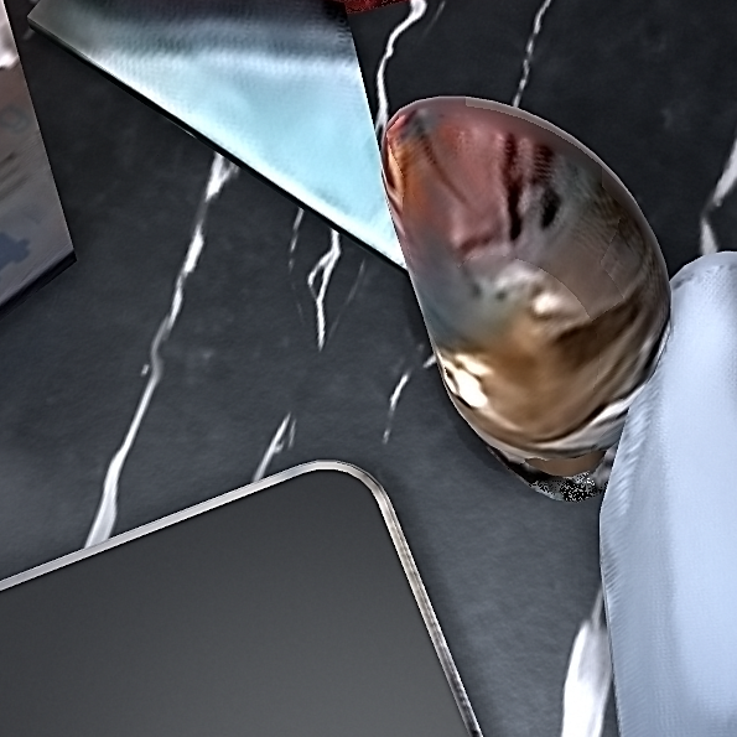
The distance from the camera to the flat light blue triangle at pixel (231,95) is 634 millimetres.
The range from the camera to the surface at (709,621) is 576 millimetres.
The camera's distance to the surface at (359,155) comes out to 628 millimetres.
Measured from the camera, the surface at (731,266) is 602 millimetres away.
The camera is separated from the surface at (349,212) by 623 millimetres.
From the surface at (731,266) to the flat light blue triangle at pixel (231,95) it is 93 millimetres.
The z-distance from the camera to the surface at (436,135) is 577 millimetres.
